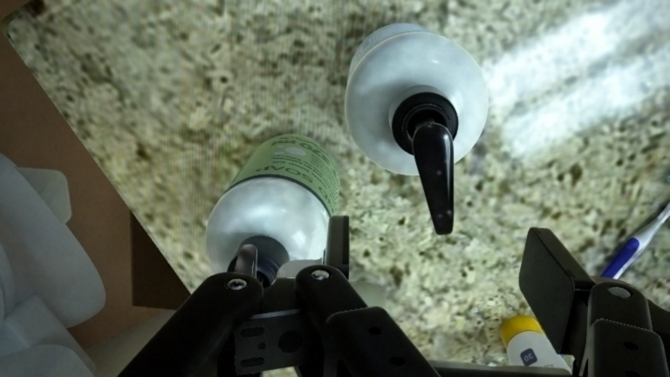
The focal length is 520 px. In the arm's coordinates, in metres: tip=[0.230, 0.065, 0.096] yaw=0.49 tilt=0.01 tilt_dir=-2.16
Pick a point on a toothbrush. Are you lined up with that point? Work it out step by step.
Toothbrush: at (619, 263)
Going straight down, the gripper lands at: (412, 170)
Gap right in the picture ~ 0.170 m
Gap up in the picture ~ -0.098 m
Picture right, in the arm's axes = (cos(yaw), sin(yaw)) = (cos(0.49), sin(0.49)) = (0.882, 0.471)
Picture up, in the arm's axes = (-sin(yaw), cos(yaw)) = (-0.471, 0.882)
Move = gap right * picture right + gap up * picture up = 0.170 * (0.882, 0.471) + (-0.098) * (-0.471, 0.882) = (0.196, -0.006) m
New position = tip + move = (0.230, 0.065) + (0.196, -0.006) = (0.426, 0.059) m
Length of the move = sqrt(0.196**2 + (-0.006)**2) = 0.196 m
Lined up (within 0.02 m)? 0.196 >= 0.02, so no
